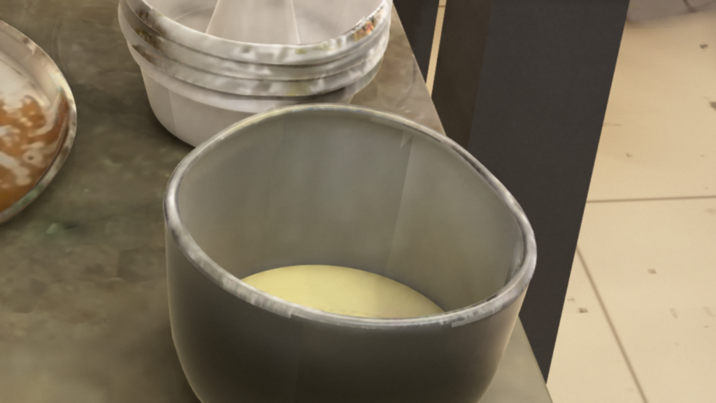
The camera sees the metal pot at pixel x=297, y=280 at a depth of 4.6 feet.
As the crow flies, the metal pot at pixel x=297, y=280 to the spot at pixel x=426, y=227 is 0.3 feet.
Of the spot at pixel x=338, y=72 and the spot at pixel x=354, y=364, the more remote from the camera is the spot at pixel x=338, y=72.
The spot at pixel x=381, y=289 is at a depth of 4.6 feet.
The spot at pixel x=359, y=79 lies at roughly 4.9 feet from the camera.
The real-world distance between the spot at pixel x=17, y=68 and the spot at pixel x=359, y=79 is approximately 0.9 feet.
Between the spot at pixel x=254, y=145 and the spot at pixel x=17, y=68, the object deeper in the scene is the spot at pixel x=17, y=68.
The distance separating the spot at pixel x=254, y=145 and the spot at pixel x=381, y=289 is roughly 0.4 feet.
